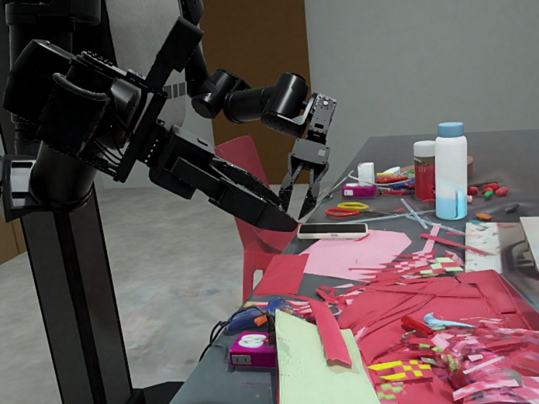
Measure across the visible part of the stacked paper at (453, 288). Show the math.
Real size: about 9.5 cm
Opposite edges: (425, 286), (480, 290)
Apparent size = sqrt((480 - 425)^2 + (290 - 286)^2) = 55 px
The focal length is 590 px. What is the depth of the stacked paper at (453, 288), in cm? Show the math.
Distance from the camera = focal length * real size / apparent size = 590 * 9.5 / 55 = 101.9 cm
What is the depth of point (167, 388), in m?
1.61
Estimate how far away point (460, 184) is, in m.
1.45
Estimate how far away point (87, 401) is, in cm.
126.1
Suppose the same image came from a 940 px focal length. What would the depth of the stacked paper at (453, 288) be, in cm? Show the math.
Distance from the camera = focal length * real size / apparent size = 940 * 9.5 / 55 = 162.4 cm
